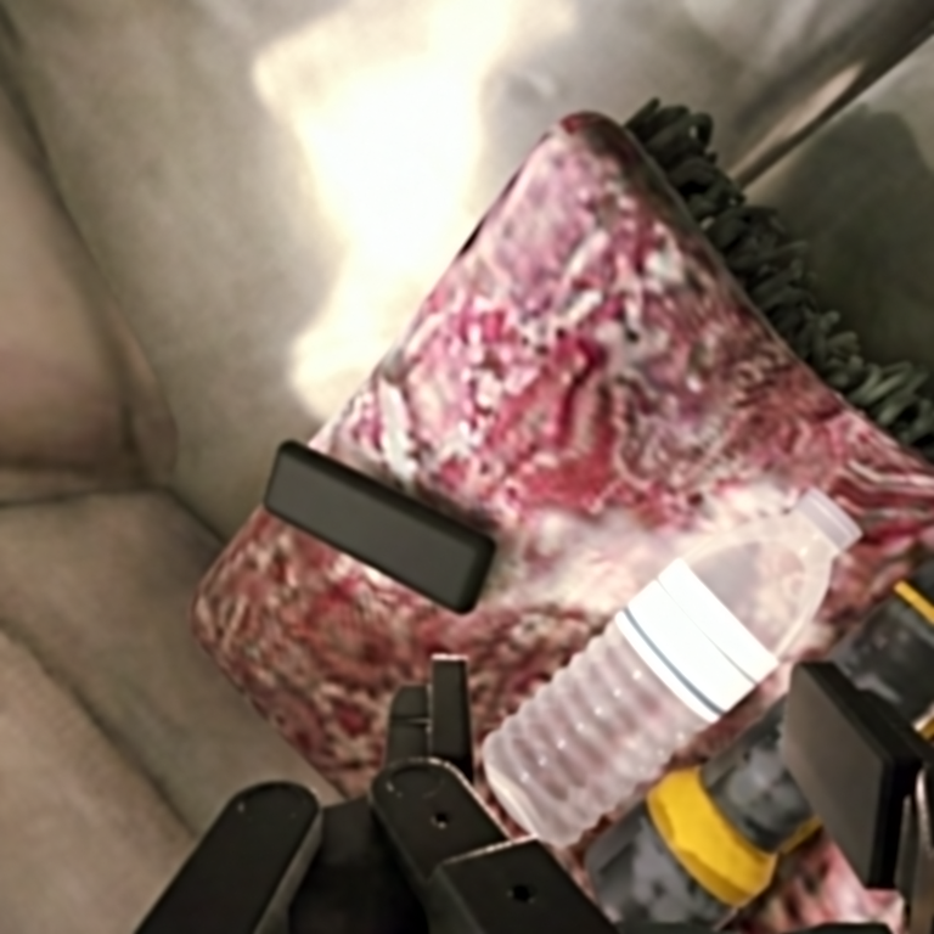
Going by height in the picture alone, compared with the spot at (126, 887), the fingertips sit higher.
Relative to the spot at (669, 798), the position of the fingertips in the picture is higher.
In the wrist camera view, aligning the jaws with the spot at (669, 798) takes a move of 6.2 centimetres right and 14.7 centimetres down.
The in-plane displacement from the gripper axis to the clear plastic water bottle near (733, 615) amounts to 8.4 centimetres right and 6.2 centimetres down.
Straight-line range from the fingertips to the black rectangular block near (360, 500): 25.3 centimetres.
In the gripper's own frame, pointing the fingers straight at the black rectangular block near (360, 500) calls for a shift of 7.6 centimetres left and 2.5 centimetres down.
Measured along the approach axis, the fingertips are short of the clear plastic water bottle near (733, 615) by 19.0 centimetres.
